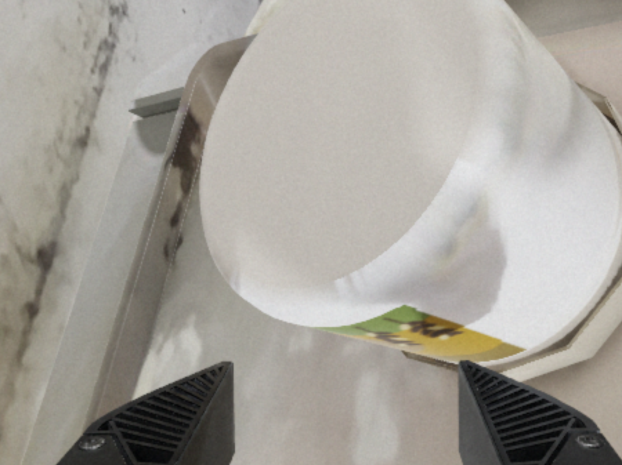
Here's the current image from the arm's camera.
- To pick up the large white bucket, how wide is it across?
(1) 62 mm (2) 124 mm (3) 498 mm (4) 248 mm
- (2) 124 mm
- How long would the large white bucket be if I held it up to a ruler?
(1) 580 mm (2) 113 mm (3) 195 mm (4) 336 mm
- (3) 195 mm
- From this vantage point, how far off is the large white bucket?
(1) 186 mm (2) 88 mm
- (1) 186 mm
